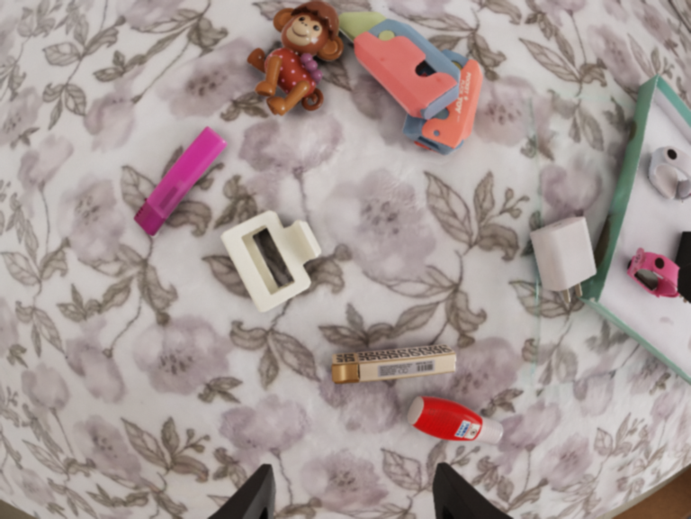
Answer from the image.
The estimated depth of the white plug charger located at <554, 262> from the camera is 209 mm.
Relative to the camera, the thin rectangular box located at <416, 365> sits at a depth of 213 mm.
The distance from the camera to the magenta plastic lighter located at <170, 186> is 207 mm.
